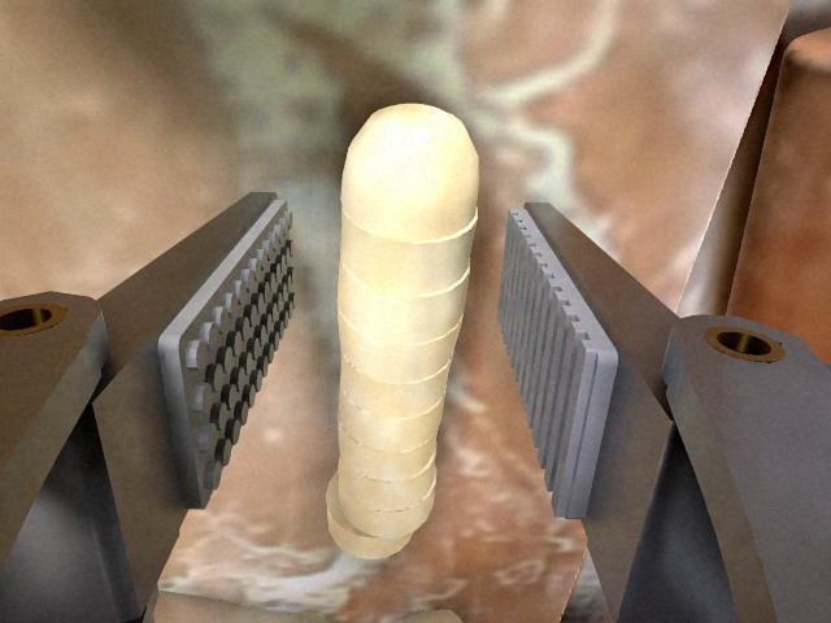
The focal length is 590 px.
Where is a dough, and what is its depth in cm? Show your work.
Location: (361, 304)
Edge pixels: (337, 297), (464, 303)
Span in the image = sqrt((464 - 337)^2 + (303 - 297)^2) = 127 px
Real span ≈ 2.4 cm
Distance = focal length * real span / span in the image = 590 * 2.4 / 127 = 11.1 cm
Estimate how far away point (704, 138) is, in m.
0.12
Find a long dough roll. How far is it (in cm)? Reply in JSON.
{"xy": [355, 515], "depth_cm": 15.0}
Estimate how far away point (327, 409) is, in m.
0.16
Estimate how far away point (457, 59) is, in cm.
10.4
